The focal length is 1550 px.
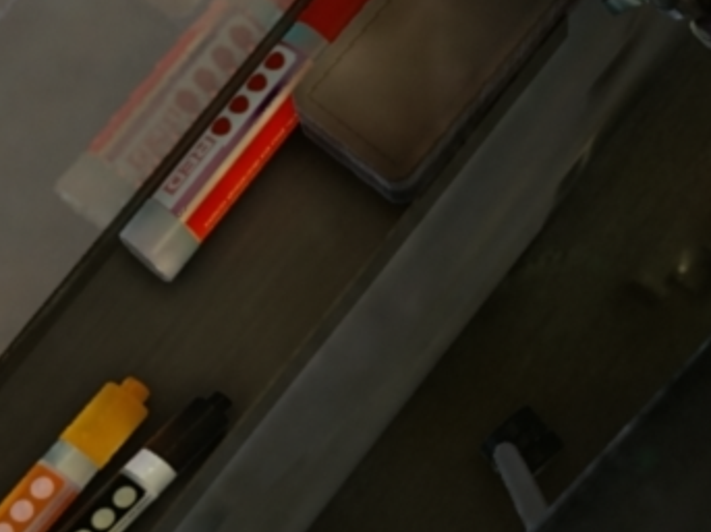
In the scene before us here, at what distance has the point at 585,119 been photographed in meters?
1.25

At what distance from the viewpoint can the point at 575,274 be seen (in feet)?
4.69

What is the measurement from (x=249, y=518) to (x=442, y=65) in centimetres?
65.3

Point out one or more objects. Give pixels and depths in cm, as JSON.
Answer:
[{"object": "red marker", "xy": [249, 133], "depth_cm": 52.4}, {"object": "whiteboard eraser", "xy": [465, 36], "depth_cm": 51.1}]

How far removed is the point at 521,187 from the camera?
1195 mm

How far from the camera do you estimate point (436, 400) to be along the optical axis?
141.1 cm

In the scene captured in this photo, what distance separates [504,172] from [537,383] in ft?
1.19

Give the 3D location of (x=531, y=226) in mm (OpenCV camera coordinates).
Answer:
(157, -35, 1381)

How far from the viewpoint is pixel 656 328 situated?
4.635ft

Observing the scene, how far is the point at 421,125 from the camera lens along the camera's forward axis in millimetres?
504

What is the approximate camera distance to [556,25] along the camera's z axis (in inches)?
20.66

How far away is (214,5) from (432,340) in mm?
848

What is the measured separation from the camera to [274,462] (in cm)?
105.0

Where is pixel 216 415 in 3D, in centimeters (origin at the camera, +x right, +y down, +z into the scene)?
(-4.5, 4.8, 49.8)
